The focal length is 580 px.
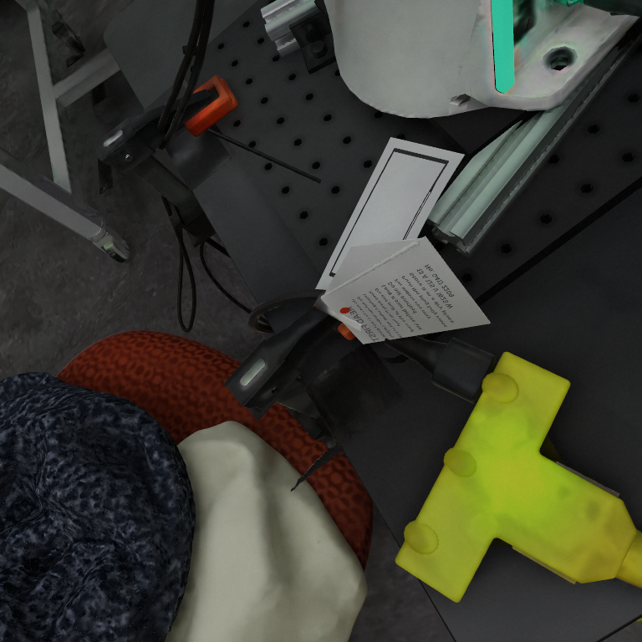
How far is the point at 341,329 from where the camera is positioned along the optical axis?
315mm

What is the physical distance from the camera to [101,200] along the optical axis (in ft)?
5.326

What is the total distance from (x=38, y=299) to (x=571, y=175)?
5.179 ft

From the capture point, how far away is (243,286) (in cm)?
133.5

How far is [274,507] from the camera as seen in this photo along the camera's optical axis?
0.561 meters

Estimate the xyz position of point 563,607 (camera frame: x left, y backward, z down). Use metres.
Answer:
(-0.108, -0.258, 0.128)

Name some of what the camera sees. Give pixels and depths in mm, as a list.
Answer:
- yellow power outlet splitter (514, 420): 253 mm

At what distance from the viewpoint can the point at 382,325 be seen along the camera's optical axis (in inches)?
11.02

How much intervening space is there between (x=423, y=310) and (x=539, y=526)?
0.103 metres

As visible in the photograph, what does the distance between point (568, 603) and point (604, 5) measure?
273mm

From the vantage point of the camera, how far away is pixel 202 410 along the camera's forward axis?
696mm

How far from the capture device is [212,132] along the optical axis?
224 millimetres

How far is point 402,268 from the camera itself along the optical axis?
23.8 cm

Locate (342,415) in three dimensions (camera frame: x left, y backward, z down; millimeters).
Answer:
(-12, -324, 53)

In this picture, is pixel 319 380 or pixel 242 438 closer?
pixel 319 380

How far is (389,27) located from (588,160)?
12.6cm

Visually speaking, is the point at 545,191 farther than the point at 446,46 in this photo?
Yes
